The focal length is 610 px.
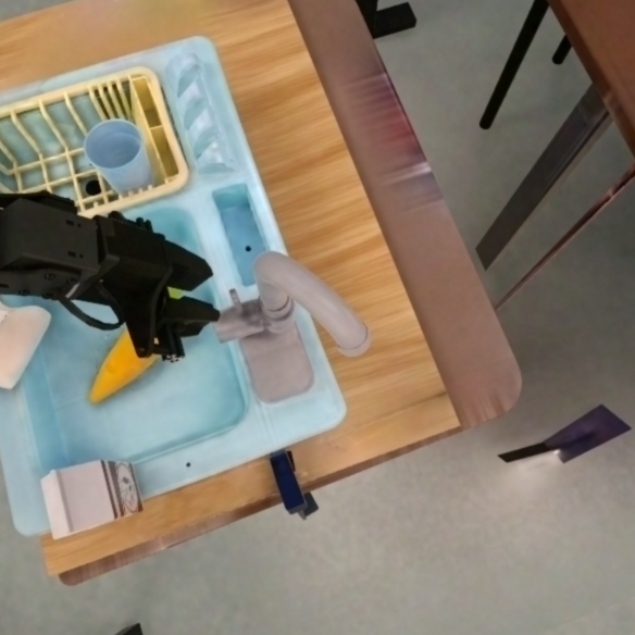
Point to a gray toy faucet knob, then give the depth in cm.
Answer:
[234, 322], 44.9 cm

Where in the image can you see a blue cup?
(107, 148)

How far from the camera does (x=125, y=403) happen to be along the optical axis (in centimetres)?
54.1

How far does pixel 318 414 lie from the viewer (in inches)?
19.09

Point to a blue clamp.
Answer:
(287, 468)

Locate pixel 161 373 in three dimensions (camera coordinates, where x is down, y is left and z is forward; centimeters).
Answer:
(5.0, 14.0, 54.9)

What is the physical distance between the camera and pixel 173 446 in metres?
0.528

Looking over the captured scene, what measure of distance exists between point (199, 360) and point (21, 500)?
0.178m

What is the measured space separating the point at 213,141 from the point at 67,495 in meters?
0.308

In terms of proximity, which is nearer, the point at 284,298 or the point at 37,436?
the point at 284,298

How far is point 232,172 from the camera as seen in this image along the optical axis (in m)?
0.540

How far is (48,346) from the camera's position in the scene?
55.4 cm

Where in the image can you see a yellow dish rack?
(167, 167)

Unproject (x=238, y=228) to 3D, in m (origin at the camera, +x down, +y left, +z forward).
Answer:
(-0.082, 0.074, 0.568)

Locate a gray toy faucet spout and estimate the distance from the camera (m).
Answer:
(275, 273), 0.350 m

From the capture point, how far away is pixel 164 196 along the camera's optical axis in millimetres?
536

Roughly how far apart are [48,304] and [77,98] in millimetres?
193

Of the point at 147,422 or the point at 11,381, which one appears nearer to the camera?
the point at 11,381

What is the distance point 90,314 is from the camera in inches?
22.14

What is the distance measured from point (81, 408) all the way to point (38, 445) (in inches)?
2.31

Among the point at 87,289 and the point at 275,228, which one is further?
the point at 275,228

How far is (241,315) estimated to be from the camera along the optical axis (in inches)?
17.71
